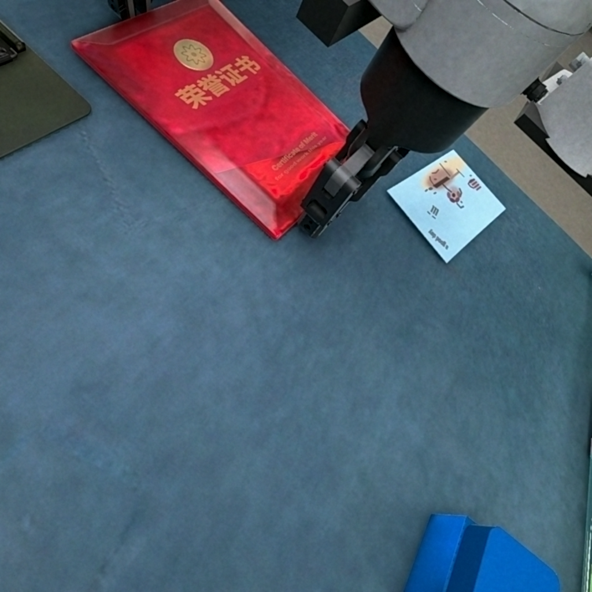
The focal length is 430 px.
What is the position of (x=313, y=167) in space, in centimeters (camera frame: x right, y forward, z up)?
(1.5, 39.0, 11.5)

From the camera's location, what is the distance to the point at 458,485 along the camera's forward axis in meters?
0.340

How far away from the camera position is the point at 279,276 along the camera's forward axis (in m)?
0.349

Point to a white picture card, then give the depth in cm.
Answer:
[433,192], 46.5 cm

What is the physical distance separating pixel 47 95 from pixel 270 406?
0.284 metres

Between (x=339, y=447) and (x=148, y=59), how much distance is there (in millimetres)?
345

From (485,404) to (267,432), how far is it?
0.205 m

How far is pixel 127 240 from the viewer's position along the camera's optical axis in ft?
1.017

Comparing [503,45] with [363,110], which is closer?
[503,45]

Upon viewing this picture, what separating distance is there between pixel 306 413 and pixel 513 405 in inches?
8.17

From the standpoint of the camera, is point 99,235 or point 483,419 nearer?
point 99,235

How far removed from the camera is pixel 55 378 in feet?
0.850

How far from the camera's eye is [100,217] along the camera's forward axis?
0.309 m

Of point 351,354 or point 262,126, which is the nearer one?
point 351,354

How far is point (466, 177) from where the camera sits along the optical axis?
50.0cm

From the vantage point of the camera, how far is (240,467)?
28.1cm

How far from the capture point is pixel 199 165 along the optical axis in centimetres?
35.1

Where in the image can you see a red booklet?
(232, 128)

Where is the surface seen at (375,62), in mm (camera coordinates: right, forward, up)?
(47, 258, 139)
